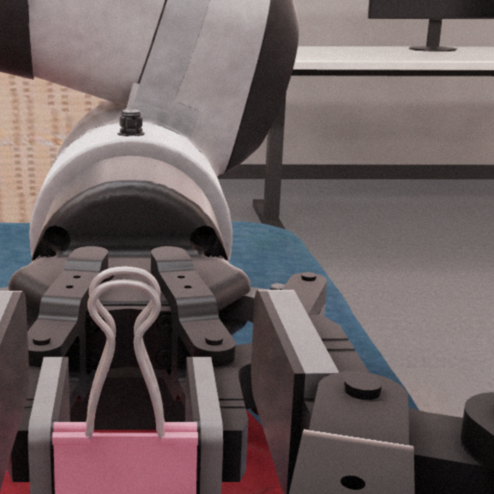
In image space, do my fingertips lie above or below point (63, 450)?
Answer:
Above.
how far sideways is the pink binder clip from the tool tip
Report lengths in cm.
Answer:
right by 0.8
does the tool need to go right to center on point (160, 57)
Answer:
Yes.
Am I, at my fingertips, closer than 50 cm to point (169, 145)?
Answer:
Yes.
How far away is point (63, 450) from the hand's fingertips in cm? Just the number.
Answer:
4.4
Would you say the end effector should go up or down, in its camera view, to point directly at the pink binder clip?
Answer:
down
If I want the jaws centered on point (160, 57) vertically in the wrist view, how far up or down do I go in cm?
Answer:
up by 2.9
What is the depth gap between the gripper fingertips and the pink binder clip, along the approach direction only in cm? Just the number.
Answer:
2.0
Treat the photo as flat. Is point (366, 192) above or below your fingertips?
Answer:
Above.
